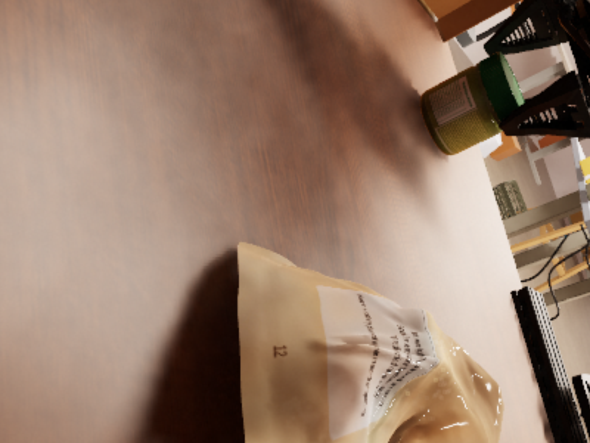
Input: How much distance separates the camera from the small jar @ [457, 107]?
Output: 0.536 m
Input: Determine the physical width of the small jar @ [457, 107].
Output: 0.061 m
